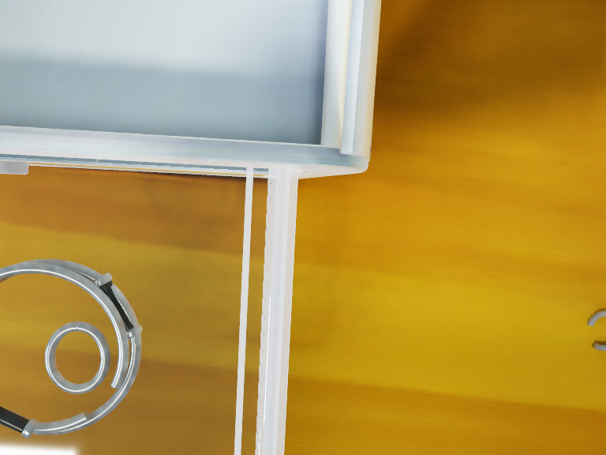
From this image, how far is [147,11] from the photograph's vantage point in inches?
3.60

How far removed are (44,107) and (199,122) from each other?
26 millimetres

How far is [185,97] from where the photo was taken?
0.09 meters

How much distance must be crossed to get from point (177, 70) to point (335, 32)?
28 mm

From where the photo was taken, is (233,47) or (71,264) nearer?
(233,47)

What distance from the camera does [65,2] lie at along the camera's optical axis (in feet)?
0.29

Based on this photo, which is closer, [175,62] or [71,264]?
[175,62]

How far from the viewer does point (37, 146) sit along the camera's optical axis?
2.77 inches

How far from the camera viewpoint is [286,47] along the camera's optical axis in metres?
0.09

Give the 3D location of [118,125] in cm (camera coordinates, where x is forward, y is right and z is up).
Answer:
(9.3, -3.2, 1.8)

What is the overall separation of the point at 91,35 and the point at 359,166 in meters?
0.05

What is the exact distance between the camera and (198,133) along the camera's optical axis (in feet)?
0.31

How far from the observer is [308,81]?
9.5 centimetres

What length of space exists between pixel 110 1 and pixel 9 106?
25mm

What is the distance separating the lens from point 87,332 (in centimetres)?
15.1

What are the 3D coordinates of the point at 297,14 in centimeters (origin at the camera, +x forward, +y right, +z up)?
(9.4, -0.1, 3.8)
